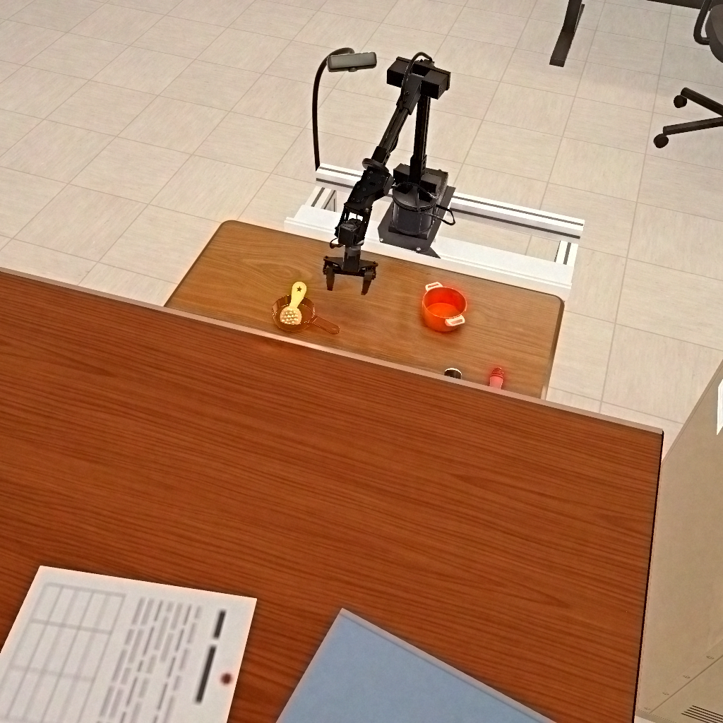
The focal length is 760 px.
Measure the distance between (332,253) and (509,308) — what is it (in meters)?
0.39

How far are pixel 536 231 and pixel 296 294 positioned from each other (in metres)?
0.60

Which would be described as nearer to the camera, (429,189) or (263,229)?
(429,189)

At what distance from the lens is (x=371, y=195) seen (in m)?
1.32

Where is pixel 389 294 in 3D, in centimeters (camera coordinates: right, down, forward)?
(5.6, -13.5, 152.7)

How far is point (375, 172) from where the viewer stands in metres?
1.31

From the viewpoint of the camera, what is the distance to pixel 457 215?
5.735ft

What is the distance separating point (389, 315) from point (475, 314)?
0.17 meters

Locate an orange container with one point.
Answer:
(445,302)

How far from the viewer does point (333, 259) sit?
4.544 feet

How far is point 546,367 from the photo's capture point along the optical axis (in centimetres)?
141.2

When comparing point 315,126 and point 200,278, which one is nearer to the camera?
point 200,278

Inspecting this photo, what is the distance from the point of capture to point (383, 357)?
141.6cm

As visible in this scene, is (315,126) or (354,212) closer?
(354,212)

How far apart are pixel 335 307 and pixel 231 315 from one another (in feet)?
0.67

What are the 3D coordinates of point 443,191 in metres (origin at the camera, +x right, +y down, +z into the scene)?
(0.184, -0.381, 1.692)

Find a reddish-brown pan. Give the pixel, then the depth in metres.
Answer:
(306, 307), 1.493 metres

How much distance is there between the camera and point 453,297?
1.49 meters

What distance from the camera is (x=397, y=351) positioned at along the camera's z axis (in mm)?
1428
